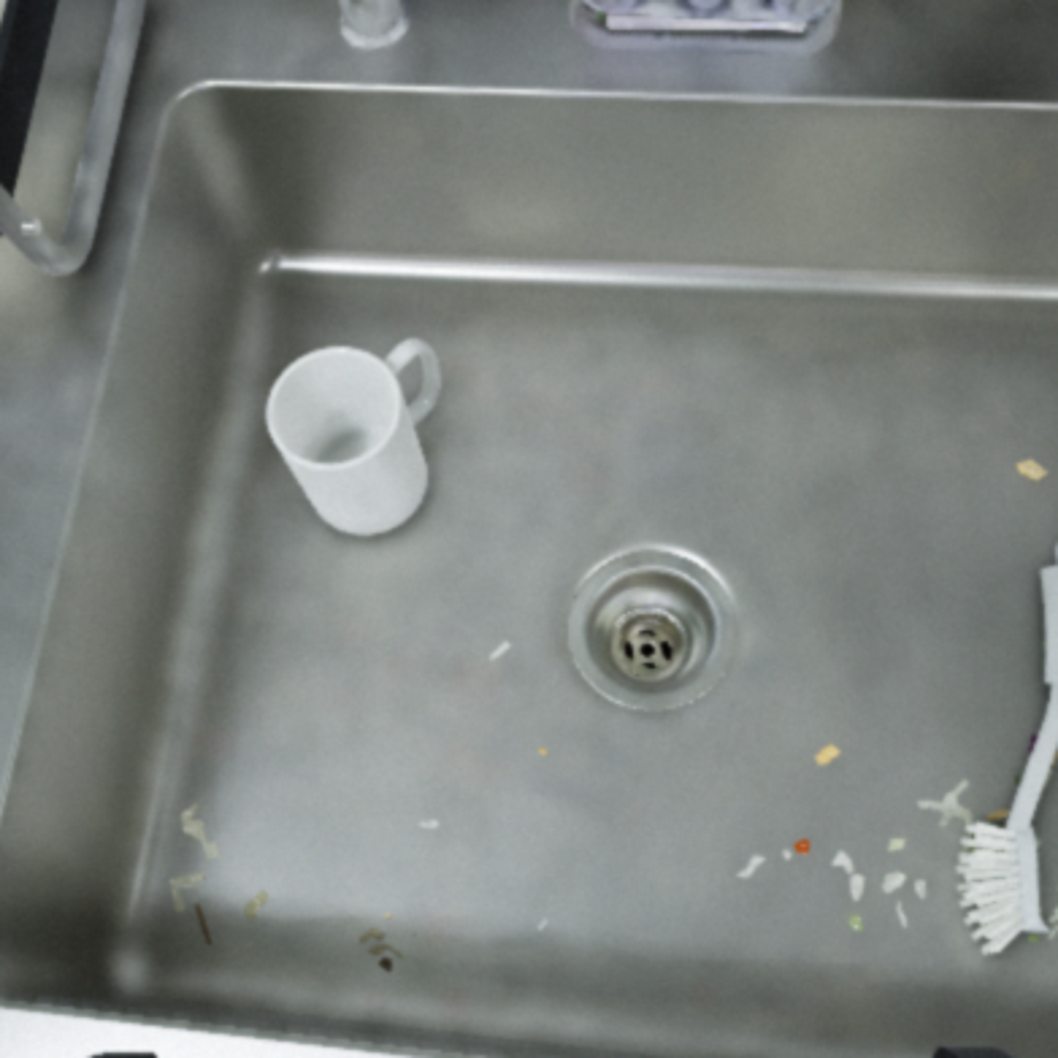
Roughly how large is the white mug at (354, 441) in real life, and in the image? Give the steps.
Real size ≈ 12.2 cm
Edges: (354, 349), (354, 533)
Apparent size = 533 - 349 = 184 px
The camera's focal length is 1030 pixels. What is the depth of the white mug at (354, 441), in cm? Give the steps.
Distance from the camera = focal length * real size / apparent size = 1030 * 12.2 / 184 = 68.3 cm
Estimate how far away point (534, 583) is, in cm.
70.1
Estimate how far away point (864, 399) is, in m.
0.71
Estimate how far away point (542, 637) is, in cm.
69.0
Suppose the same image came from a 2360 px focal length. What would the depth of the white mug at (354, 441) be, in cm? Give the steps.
Distance from the camera = focal length * real size / apparent size = 2360 * 12.2 / 184 = 156.5 cm
